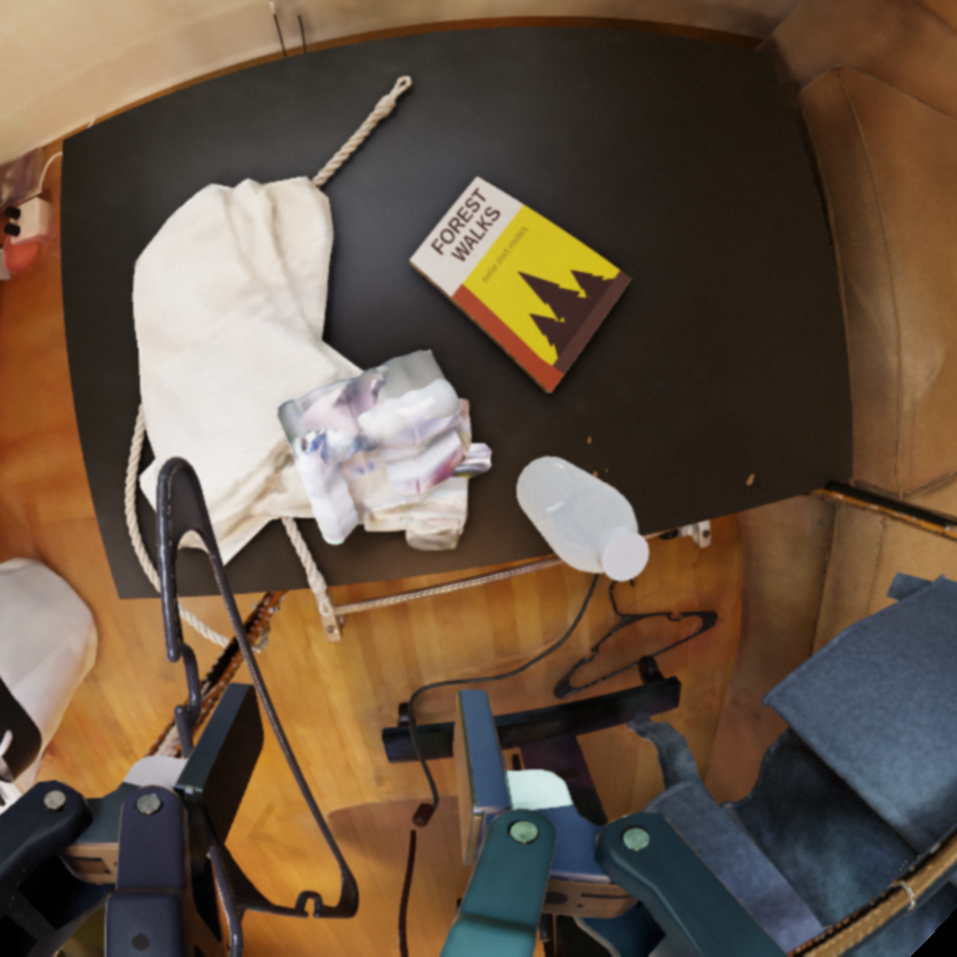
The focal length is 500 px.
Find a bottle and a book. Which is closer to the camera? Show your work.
Bottle: at (593, 538), depth ≈ 27.9 cm
Book: at (480, 248), depth ≈ 42.0 cm
Depths: 27.9 < 42.0
Answer: bottle
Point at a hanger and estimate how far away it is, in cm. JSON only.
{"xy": [710, 617], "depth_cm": 92.8}
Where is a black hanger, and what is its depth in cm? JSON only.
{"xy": [182, 485], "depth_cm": 25.2}
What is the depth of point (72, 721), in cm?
102.8
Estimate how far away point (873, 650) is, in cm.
21.5
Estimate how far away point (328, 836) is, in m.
0.304
